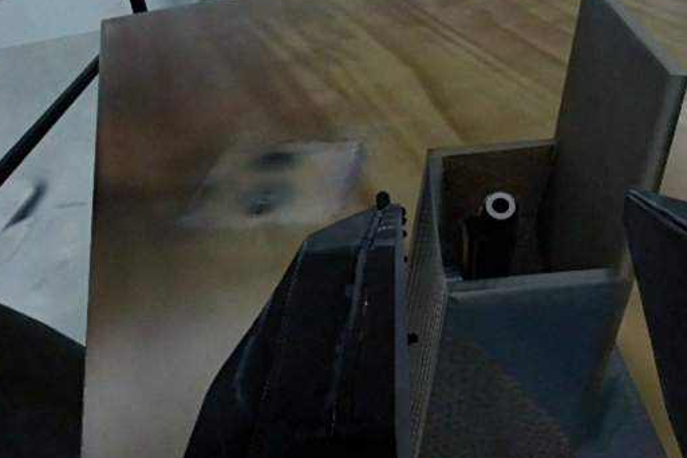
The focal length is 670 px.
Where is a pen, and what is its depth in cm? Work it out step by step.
Pixel: (500, 232)
Edges: (463, 235), (518, 235)
Size in the image = 518 - 463 = 55 px
Actual size ≈ 1.4 cm
Depth = focal length · actual size / size in the image = 670 · 1.4 / 55 = 17.1 cm
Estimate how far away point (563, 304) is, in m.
0.18
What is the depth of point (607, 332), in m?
0.19
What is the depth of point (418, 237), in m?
0.26
